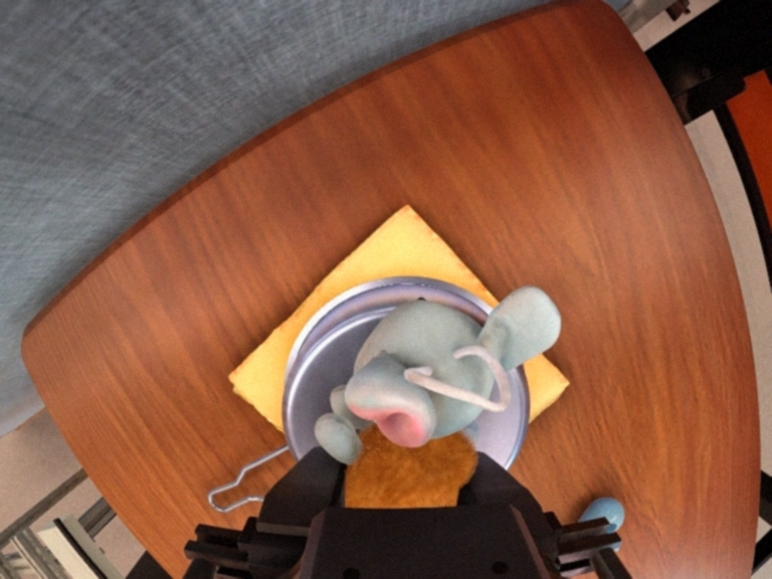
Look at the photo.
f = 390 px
the depth at the cloth at (404, 233) (centimetres)?
15
in gripper-cam coordinates, is the cloth at (404, 233) an up move or a down move?
up
